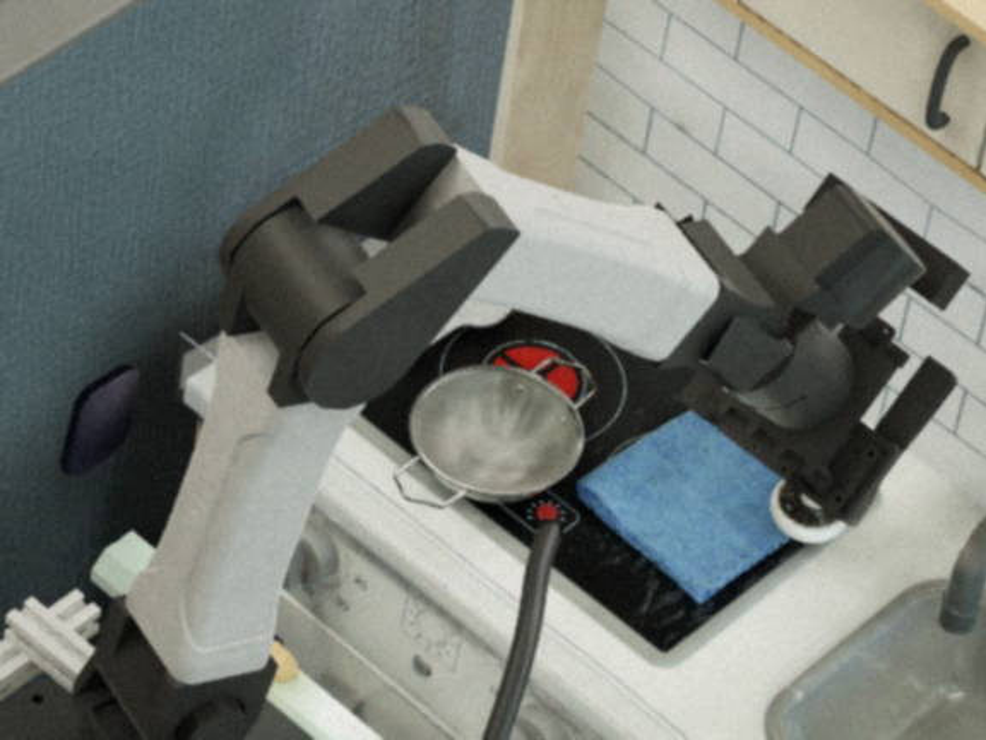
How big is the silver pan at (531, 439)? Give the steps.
Physical size ≈ 9.9 cm
Opposite edges: (410, 441), (583, 425)
Size in the image = √((583 − 410)² + (441 − 425)²) = 174 px
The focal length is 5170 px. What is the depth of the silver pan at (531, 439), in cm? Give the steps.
Depth = focal length × physical size ÷ size in the image = 5170 × 9.9 ÷ 174 = 294.2 cm
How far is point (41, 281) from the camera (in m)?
2.92
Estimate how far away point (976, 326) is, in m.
2.89
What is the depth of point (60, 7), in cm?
279.5
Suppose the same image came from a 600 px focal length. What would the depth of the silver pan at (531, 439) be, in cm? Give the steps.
Depth = focal length × physical size ÷ size in the image = 600 × 9.9 ÷ 174 = 34.1 cm
